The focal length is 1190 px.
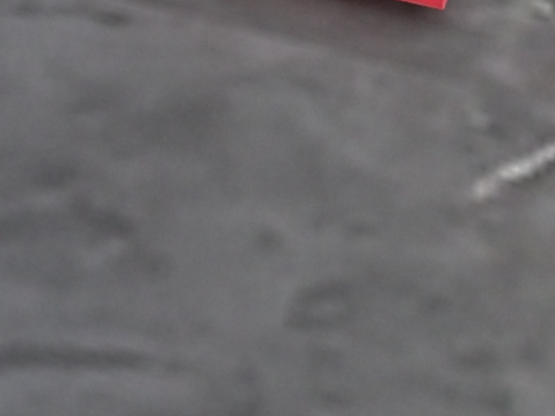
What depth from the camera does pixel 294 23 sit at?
34.2cm

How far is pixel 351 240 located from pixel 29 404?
89mm

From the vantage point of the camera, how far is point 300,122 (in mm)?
328

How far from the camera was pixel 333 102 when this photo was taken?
0.33 metres

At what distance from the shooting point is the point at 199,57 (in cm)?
33.6

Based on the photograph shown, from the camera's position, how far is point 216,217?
315 mm

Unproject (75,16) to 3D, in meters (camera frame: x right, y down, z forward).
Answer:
(-0.057, -0.054, 0.341)

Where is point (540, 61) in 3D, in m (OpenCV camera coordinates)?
(0.076, -0.042, 0.339)

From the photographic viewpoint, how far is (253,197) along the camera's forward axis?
1.041 feet

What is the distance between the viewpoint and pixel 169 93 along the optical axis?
0.33m

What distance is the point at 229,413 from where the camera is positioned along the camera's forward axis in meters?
0.29

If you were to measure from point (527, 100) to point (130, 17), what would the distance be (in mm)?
115

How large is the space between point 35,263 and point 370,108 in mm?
99

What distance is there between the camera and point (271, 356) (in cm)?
29.9

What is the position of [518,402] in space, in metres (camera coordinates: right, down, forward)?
(0.059, 0.048, 0.295)

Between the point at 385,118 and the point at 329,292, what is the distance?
0.05 m

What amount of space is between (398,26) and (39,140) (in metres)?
0.11

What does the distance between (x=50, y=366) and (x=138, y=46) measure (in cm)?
9.4
